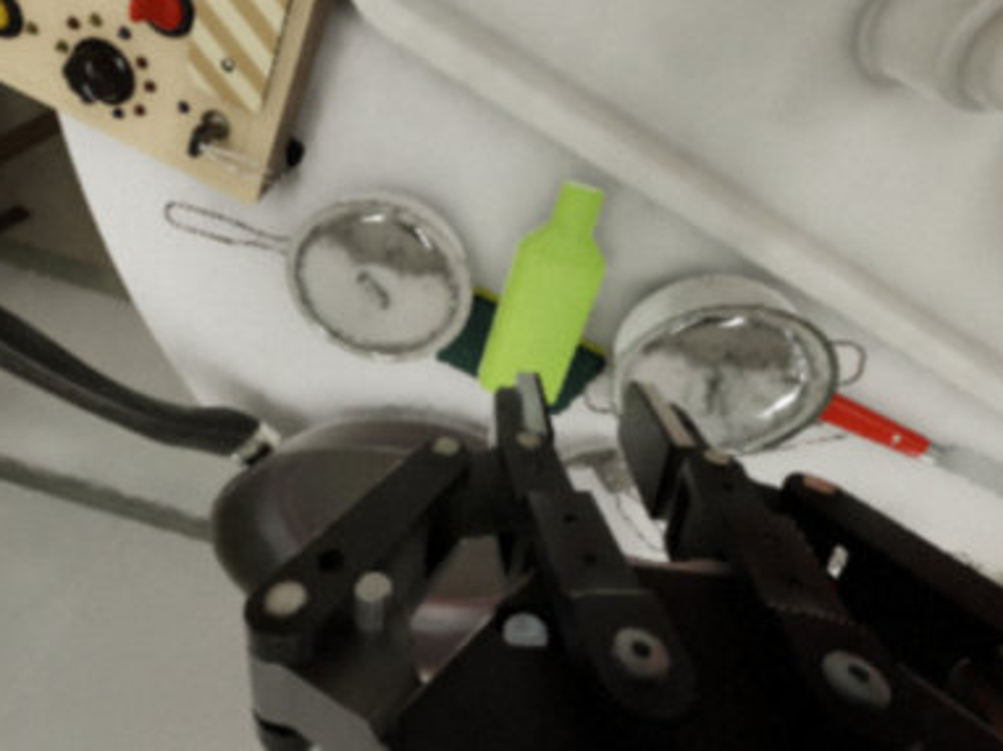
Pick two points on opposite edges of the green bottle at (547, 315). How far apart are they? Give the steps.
True span: about 4.2 cm
Opposite edges: (499, 300), (582, 326)
Span in pixels = sqrt((582 - 499)^2 + (326 - 300)^2) = 87 px
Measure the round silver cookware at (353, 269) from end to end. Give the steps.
True span: about 9.3 cm
Opposite edges: (296, 241), (458, 322)
Span in pixels = sqrt((458 - 296)^2 + (322 - 241)^2) = 181 px
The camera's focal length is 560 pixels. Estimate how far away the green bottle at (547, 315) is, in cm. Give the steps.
Depth = focal length * true span / span in pixels = 560 * 4.2 / 87 = 27.0 cm
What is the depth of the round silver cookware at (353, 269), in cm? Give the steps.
Depth = focal length * true span / span in pixels = 560 * 9.3 / 181 = 28.8 cm
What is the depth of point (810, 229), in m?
0.25
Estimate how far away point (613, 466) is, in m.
0.37
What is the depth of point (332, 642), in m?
0.08
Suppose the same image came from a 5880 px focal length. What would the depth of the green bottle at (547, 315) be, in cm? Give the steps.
Depth = focal length * true span / span in pixels = 5880 * 4.2 / 87 = 283.9 cm
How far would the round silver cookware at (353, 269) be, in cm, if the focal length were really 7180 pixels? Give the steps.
Depth = focal length * true span / span in pixels = 7180 * 9.3 / 181 = 368.9 cm
